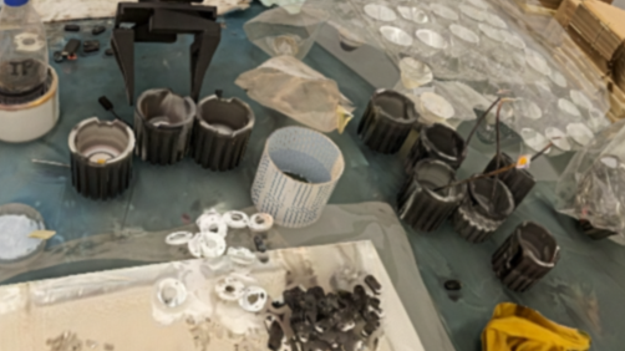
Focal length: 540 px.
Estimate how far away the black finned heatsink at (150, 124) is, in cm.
55.5
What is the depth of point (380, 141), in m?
0.62
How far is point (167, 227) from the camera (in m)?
0.50
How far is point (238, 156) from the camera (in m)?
0.55
